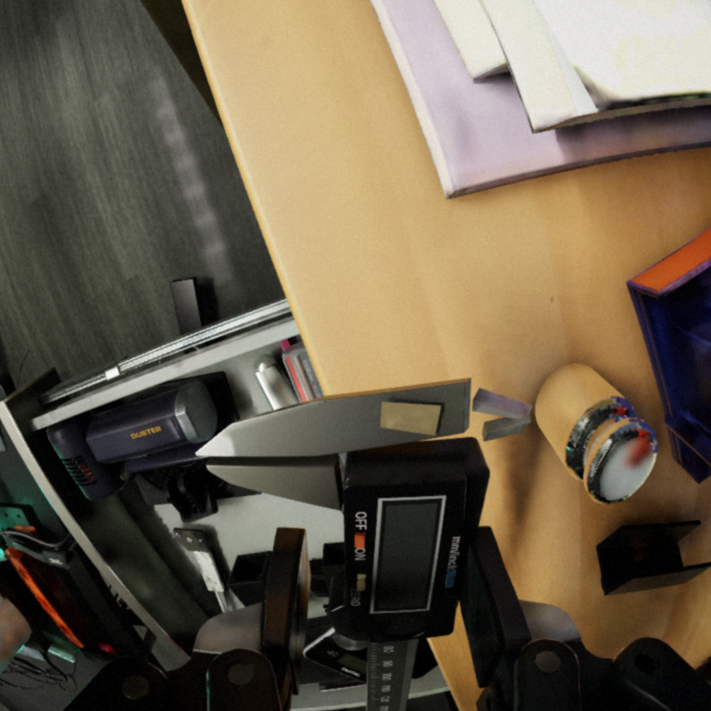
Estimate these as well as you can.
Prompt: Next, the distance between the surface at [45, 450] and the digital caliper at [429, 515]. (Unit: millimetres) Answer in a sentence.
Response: Taking depth into account, the surface at [45, 450] and the digital caliper at [429, 515] are 391 mm apart.

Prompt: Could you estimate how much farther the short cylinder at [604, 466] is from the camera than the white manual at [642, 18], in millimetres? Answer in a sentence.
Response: From the viewpoint, the short cylinder at [604, 466] is farther than the white manual at [642, 18] by approximately 62 mm.

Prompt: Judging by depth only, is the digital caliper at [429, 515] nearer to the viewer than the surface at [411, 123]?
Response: yep

